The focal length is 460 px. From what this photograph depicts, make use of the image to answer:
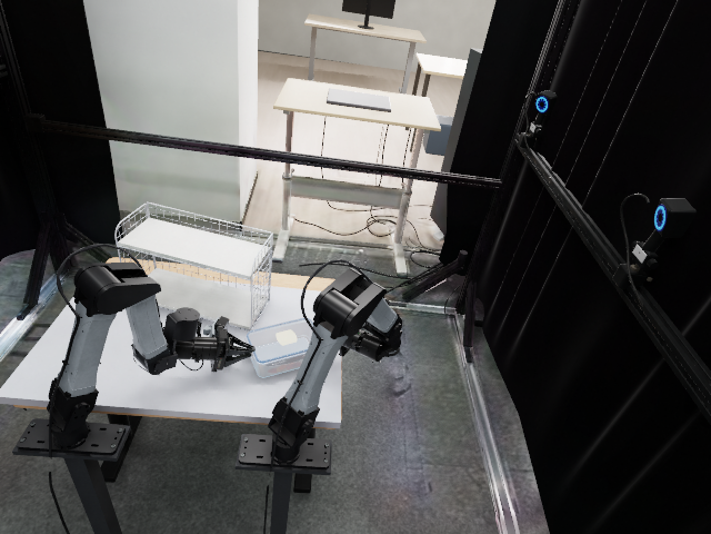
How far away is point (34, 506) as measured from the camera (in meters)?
1.487

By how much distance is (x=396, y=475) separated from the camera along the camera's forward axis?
1737mm

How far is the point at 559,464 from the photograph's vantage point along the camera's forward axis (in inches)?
55.91

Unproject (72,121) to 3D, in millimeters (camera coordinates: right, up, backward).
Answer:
(-1221, 626, -2003)

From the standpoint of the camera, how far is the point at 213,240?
4.410ft

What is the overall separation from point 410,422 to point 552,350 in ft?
2.239

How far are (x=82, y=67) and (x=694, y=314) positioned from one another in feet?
7.242

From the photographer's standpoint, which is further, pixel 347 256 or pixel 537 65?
pixel 347 256

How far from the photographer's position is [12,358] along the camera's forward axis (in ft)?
6.335

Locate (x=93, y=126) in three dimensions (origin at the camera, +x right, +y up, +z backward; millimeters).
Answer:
(-1129, 607, -2002)

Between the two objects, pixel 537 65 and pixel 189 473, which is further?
pixel 537 65

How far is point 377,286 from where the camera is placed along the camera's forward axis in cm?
93.2

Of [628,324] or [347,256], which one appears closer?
[628,324]

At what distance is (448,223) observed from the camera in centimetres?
230.4

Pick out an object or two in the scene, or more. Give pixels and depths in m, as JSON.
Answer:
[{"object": "clear plastic food container", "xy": [261, 369], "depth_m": 1.203}]

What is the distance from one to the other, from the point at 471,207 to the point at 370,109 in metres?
0.733

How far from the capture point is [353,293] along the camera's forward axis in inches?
37.71

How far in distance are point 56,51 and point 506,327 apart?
2.115 meters
